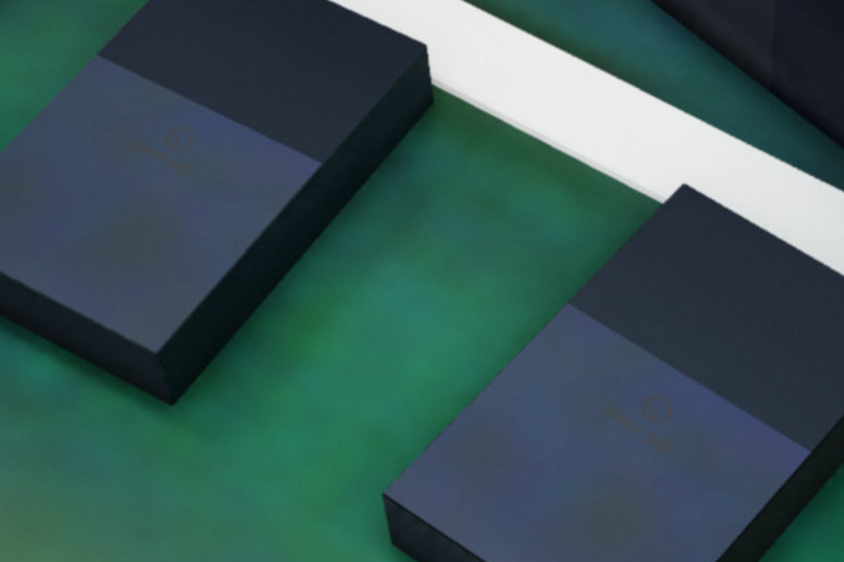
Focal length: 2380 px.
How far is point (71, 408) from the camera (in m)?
0.867
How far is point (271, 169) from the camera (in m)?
0.881
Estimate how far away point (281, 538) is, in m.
0.836
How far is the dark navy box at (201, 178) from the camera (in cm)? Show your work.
True span ≈ 11.4 cm
Edges: (78, 72), (297, 261)
Apparent span = sqrt((297 - 78)^2 + (261 - 72)^2) = 289 px
Depth = focal length * true span / apparent span = 2380 * 11.4 / 289 = 93.9 cm
